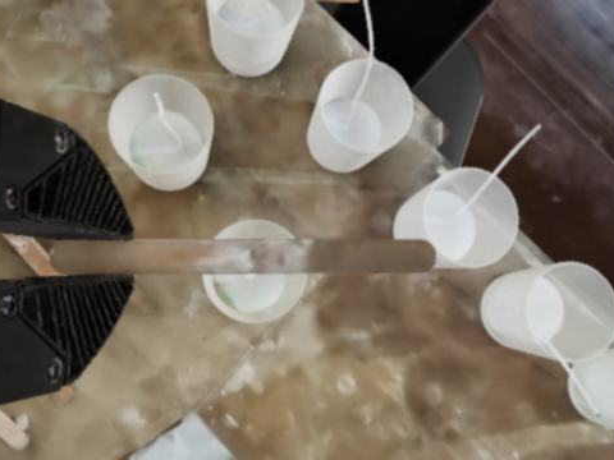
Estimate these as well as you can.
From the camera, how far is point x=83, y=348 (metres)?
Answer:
0.159 m
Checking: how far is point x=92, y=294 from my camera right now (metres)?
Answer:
0.164 m
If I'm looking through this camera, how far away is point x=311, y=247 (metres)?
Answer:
0.198 m
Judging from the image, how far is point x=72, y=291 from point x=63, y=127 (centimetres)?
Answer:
4.1 cm
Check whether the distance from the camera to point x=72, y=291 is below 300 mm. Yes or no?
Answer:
Yes
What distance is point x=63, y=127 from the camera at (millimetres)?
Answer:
151 mm
